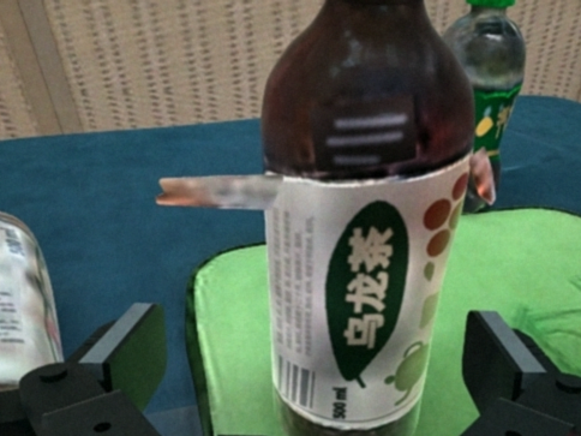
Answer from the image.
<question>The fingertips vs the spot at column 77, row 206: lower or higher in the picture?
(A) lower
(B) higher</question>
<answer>(A)</answer>
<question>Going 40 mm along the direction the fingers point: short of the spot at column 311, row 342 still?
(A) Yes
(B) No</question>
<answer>(B)</answer>
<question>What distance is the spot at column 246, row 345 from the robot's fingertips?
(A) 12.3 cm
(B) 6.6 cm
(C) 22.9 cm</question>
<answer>(A)</answer>
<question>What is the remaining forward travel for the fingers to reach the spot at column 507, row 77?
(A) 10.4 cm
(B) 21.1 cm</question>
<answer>(B)</answer>
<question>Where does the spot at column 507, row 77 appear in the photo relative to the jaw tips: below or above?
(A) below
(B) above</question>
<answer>(B)</answer>
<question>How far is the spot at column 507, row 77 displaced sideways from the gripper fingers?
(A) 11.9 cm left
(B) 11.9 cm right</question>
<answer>(B)</answer>
